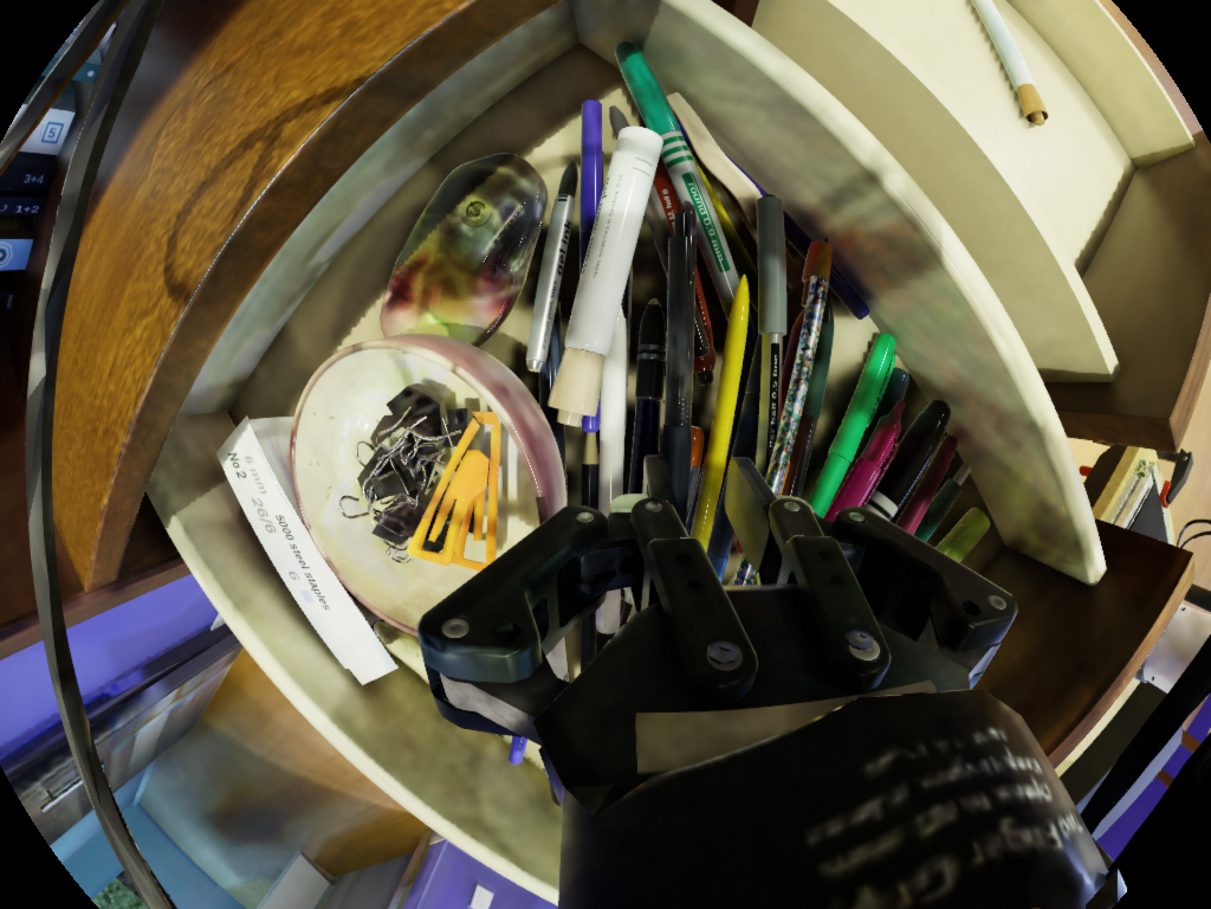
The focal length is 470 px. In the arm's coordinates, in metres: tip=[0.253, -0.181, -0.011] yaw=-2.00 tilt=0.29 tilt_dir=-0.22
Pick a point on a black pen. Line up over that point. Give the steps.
Black pen: at (680, 269)
Spot straight below the gripper: (691, 473)
Gap right in the picture ≈ -0.007 m
Gap up in the picture ≈ 0.076 m
Picture right, in the arm's axes = (cos(yaw), sin(yaw)) = (cos(-2.00), sin(-2.00)) = (-0.416, -0.909)
Picture up, in the arm's axes = (-sin(yaw), cos(yaw)) = (0.909, -0.416)
Move = gap right * picture right + gap up * picture up = -0.007 * (-0.416, -0.909) + 0.076 * (0.909, -0.416) = (0.072, -0.025) m
Goal = tip + move = (0.253, -0.181) + (0.072, -0.025) = (0.325, -0.206) m
Distance to move = sqrt(0.072^2 + (-0.025)^2) = 0.076 m
Lined up already (within 0.02 m)? 0.076 >= 0.02, so no
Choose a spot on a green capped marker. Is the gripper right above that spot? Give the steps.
Green capped marker: at (634, 64)
Spot straight below the gripper: (691, 473)
Gap right in the picture ≈ -0.024 m
Gap up in the picture ≈ 0.168 m
Picture right, in the arm's axes = (cos(yaw), sin(yaw)) = (cos(-2.00), sin(-2.00)) = (-0.416, -0.909)
Picture up, in the arm's axes = (-sin(yaw), cos(yaw)) = (0.909, -0.416)
Move = gap right * picture right + gap up * picture up = -0.024 * (-0.416, -0.909) + 0.168 * (0.909, -0.416) = (0.163, -0.048) m
Goal = tip + move = (0.253, -0.181) + (0.163, -0.048) = (0.416, -0.229) m
Distance to move = sqrt(0.163^2 + (-0.048)^2) = 0.170 m
Lined up (within 0.02 m)? 0.170 >= 0.02, so no
